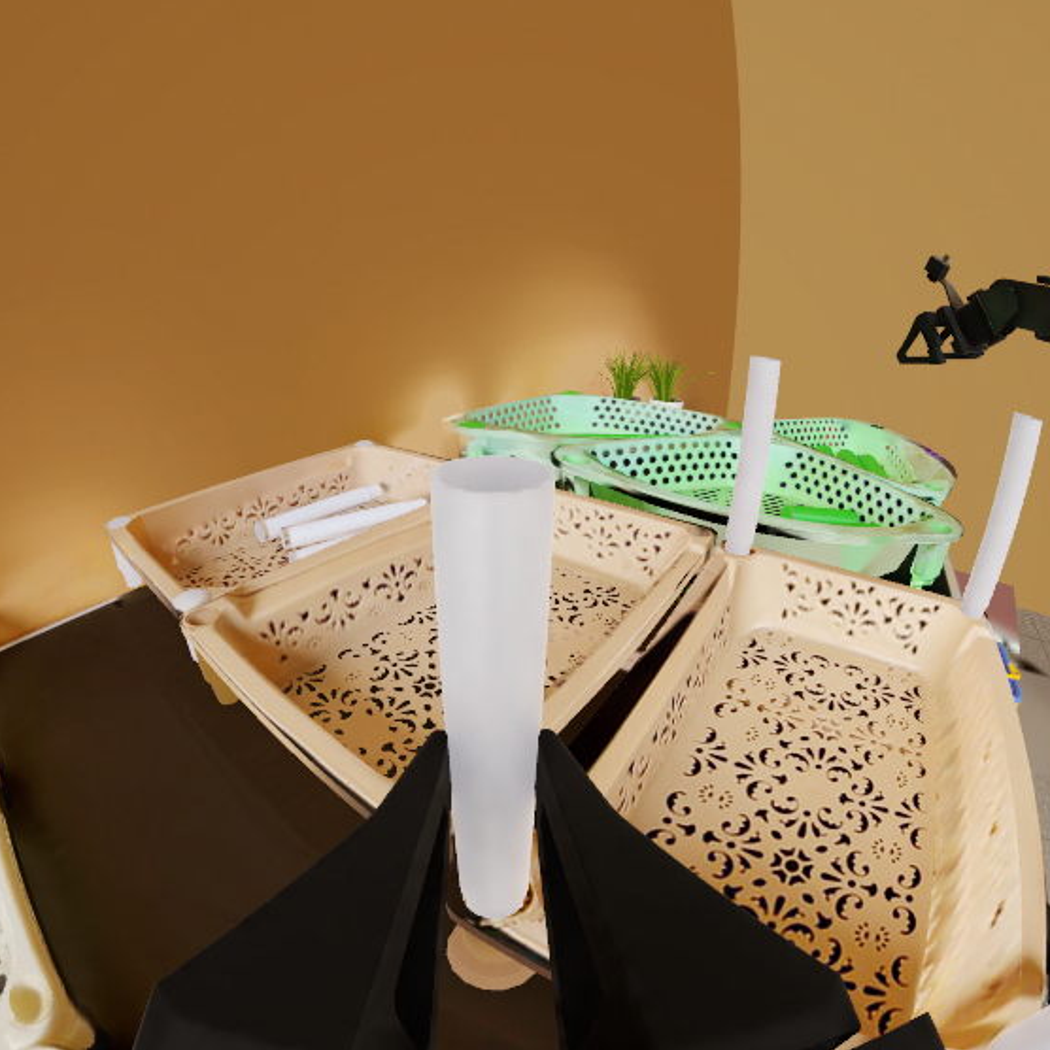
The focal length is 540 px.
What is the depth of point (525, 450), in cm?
61.2
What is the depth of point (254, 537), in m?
0.452
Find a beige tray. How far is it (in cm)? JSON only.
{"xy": [357, 607], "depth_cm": 33.0}
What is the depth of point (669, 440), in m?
0.568
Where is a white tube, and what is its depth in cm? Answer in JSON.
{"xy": [495, 707], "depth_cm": 8.5}
